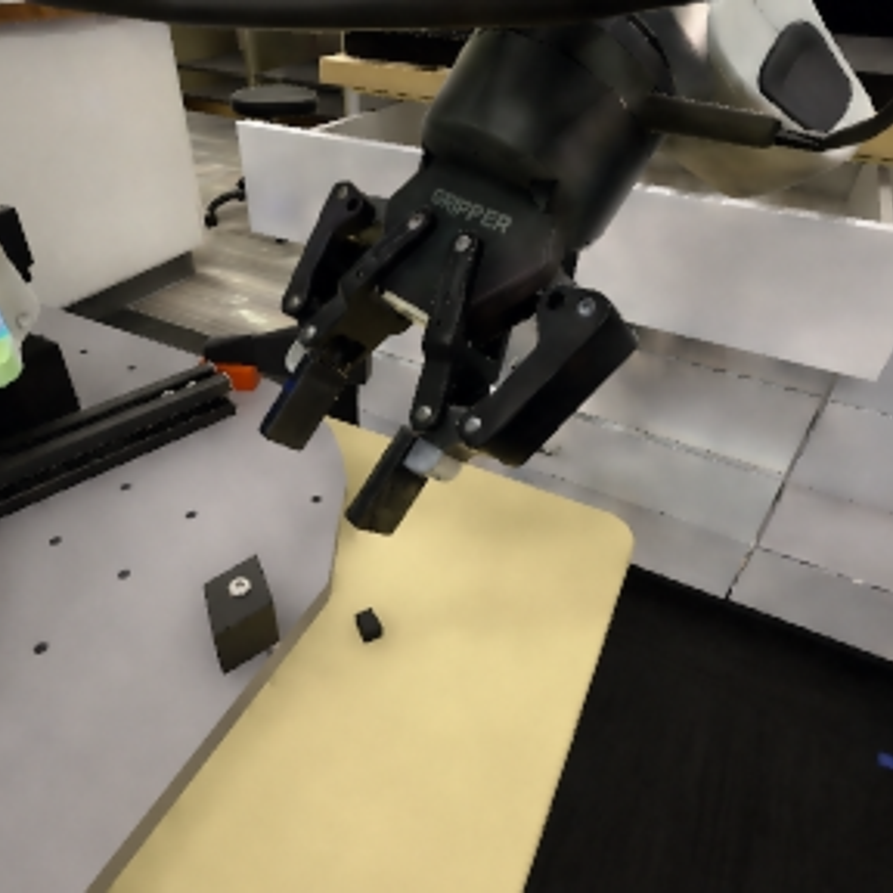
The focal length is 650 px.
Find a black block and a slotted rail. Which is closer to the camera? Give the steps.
Black block: pixel (234, 643), depth: about 23.8 cm
Slotted rail: pixel (175, 417), depth: about 35.6 cm
Compare the depths: 23.8 < 35.6
Answer: black block
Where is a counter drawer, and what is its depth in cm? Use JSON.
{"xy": [758, 413], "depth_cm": 92.4}
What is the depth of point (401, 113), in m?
1.049
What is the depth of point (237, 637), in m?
0.237
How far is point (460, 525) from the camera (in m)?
0.327
